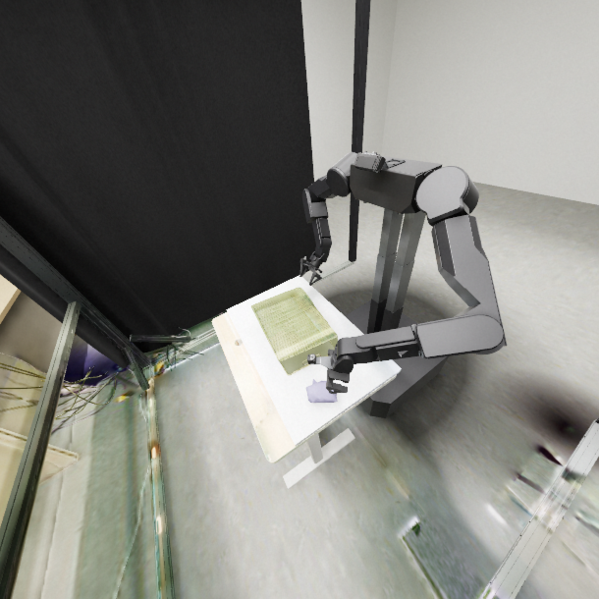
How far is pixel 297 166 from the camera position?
5.821ft

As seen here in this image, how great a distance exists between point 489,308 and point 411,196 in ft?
1.175

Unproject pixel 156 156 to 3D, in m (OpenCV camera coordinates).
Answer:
(-0.834, -0.828, 1.302)

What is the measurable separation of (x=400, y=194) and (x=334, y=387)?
61.4 centimetres

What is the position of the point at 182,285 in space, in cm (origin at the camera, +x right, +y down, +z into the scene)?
(-94.2, -10.9, 179.8)

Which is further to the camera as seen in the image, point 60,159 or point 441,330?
point 60,159

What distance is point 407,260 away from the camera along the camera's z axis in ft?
3.161

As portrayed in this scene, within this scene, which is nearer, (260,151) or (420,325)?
(420,325)

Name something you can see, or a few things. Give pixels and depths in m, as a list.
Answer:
- purple folded cloth [321, 394]: 0.831 m
- green woven basket [296, 333]: 0.968 m

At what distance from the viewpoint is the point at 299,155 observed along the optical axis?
5.709 feet

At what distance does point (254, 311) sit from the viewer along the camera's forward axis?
1.091m

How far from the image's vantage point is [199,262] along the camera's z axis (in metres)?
1.776

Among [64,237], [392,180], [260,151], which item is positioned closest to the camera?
[392,180]

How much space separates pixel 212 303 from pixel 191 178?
1022 millimetres

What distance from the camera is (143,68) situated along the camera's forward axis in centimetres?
109.8

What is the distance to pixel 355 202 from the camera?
6.675 ft

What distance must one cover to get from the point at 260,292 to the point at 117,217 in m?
1.243

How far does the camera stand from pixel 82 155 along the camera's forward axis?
3.748ft
